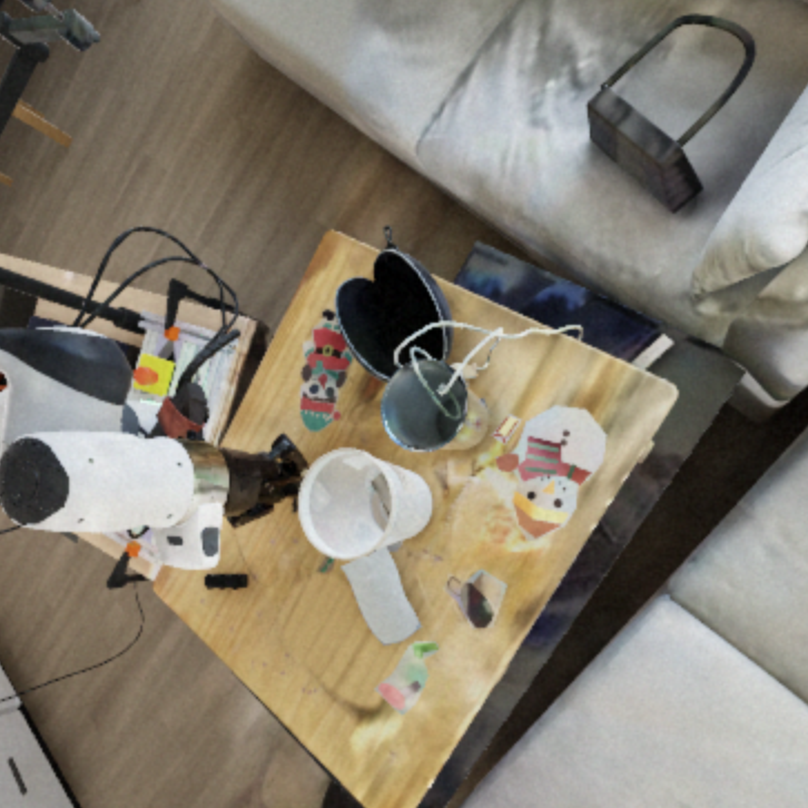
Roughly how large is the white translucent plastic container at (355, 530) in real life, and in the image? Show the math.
True size ≈ 15.5 cm
Opposite edges: (298, 505), (431, 505)
Size in the image = 431 − 298 = 133 px
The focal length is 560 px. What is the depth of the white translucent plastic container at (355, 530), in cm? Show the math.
Distance from the camera = focal length × true size ÷ size in the image = 560 × 15.5 ÷ 133 = 65.3 cm
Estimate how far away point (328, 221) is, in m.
1.930
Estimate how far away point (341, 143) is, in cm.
192.9
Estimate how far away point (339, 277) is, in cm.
75.9
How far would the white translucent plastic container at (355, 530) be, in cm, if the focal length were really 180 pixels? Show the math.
Distance from the camera = focal length × true size ÷ size in the image = 180 × 15.5 ÷ 133 = 21.0 cm
